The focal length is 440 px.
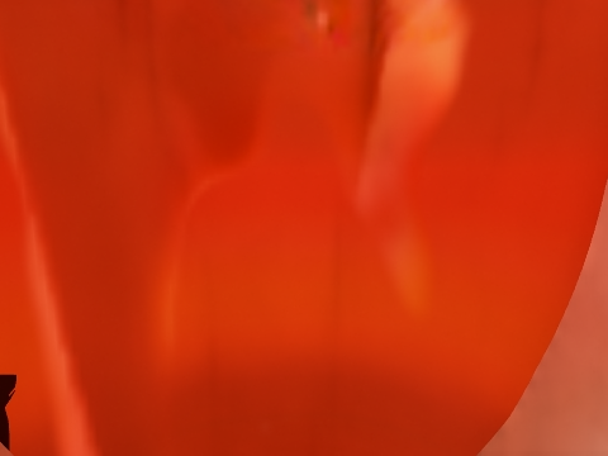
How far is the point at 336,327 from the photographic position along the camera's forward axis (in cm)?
8.9

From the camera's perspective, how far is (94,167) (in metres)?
0.074

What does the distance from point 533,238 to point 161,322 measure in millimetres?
65

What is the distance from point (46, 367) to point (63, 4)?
0.055 m

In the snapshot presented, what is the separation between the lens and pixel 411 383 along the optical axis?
82mm

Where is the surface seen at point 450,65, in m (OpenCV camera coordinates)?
(0.025, -0.028, 0.073)

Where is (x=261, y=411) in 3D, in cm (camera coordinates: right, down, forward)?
(-0.8, 3.7, 9.1)

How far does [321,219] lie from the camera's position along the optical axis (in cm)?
8.7

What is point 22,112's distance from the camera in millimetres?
64

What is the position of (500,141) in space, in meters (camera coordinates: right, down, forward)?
(0.031, -0.014, 0.068)

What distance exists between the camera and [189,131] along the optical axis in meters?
0.083

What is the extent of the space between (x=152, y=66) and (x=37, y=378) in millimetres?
54

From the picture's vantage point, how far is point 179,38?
8.1 centimetres

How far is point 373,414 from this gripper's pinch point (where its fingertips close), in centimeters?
2.8

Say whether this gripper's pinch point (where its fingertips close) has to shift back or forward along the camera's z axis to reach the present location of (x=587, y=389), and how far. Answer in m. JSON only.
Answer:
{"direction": "back", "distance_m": 0.050}

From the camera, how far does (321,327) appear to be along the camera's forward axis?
8.9 cm

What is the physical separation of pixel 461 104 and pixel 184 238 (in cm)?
5.5

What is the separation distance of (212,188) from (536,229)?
57mm

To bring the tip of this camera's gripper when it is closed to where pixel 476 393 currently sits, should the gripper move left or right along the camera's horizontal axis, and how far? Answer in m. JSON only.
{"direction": "right", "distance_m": 0.030}

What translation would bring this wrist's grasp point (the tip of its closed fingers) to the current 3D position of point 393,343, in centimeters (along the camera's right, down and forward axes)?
(1.9, -0.5, 1.8)

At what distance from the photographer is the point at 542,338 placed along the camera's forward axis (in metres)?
0.059

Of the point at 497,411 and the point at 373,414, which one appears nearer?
the point at 497,411
